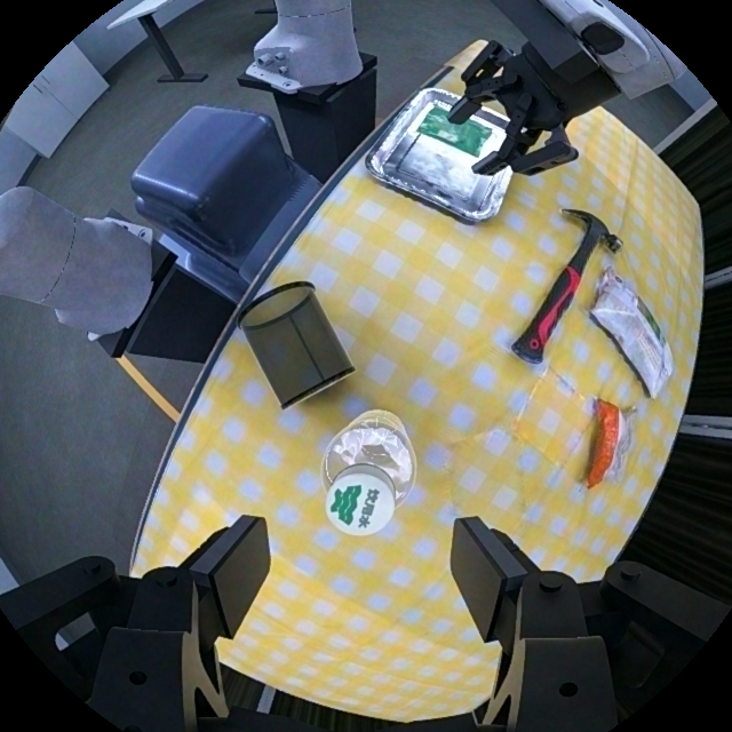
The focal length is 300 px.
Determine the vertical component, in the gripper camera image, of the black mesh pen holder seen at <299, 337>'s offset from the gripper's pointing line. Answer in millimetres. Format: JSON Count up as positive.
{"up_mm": 90}
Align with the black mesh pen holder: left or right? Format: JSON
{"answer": "left"}
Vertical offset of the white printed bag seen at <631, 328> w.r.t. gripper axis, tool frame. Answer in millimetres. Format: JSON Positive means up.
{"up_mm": 121}
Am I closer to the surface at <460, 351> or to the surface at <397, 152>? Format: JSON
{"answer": "surface at <460, 351>"}
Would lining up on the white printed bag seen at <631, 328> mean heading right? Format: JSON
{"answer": true}
